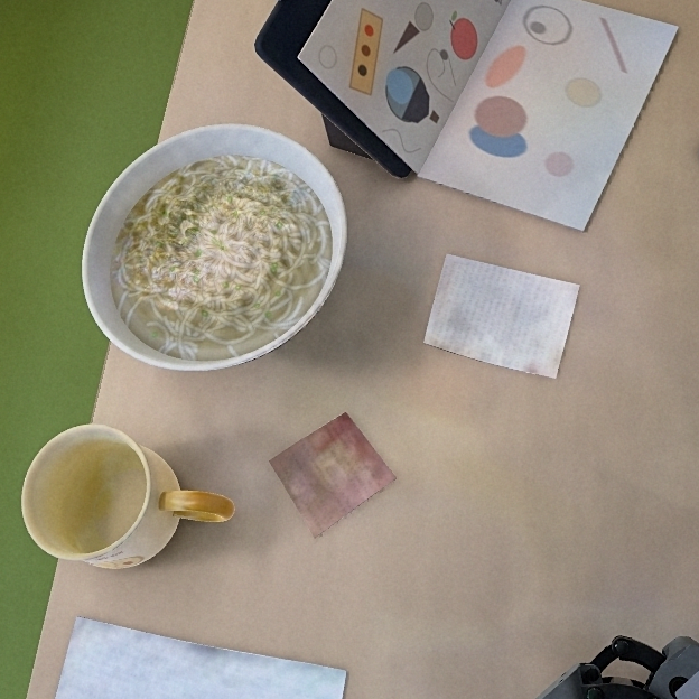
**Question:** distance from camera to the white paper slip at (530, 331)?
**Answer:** 673 mm from the camera.

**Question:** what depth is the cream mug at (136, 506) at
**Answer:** About 679 mm from the camera.

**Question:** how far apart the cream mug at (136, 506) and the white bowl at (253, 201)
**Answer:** Around 257 mm.

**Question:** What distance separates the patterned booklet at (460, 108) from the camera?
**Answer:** I'd estimate 747 mm.

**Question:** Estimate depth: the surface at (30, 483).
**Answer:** The depth is 613 mm.

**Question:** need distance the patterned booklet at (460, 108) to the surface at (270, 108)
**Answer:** Roughly 178 mm.

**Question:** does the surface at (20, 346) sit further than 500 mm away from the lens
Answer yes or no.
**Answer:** Yes.

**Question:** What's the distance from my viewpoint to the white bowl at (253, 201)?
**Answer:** Roughly 664 mm.

